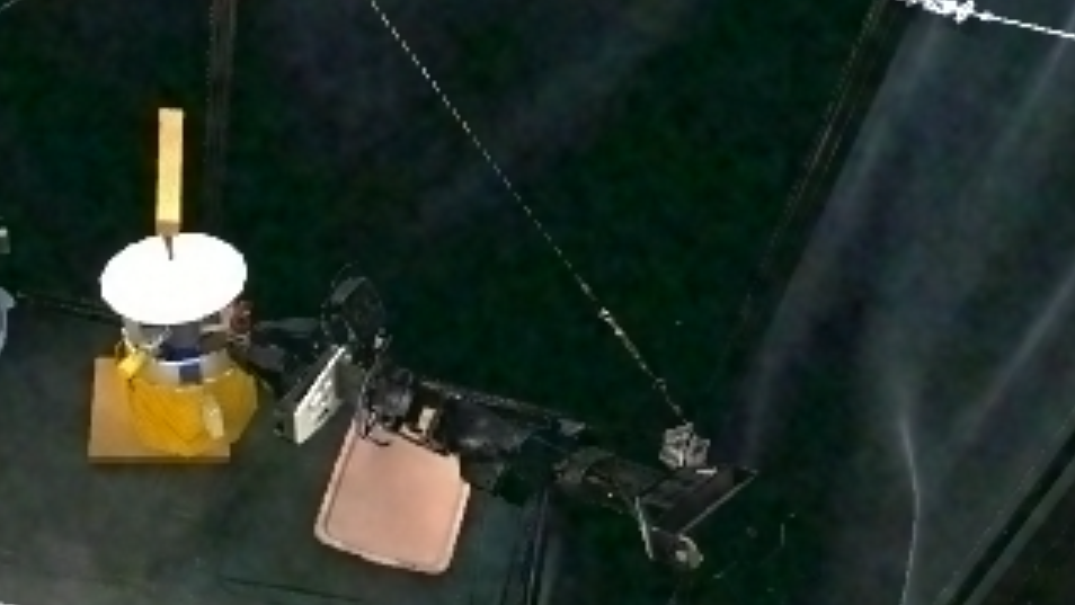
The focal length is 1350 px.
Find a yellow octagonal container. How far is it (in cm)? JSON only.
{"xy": [224, 417], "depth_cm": 131.5}
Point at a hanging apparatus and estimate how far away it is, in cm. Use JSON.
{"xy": [190, 285], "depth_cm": 123.3}
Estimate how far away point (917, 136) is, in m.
1.057
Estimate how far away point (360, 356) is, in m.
1.199
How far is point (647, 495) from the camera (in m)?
1.012
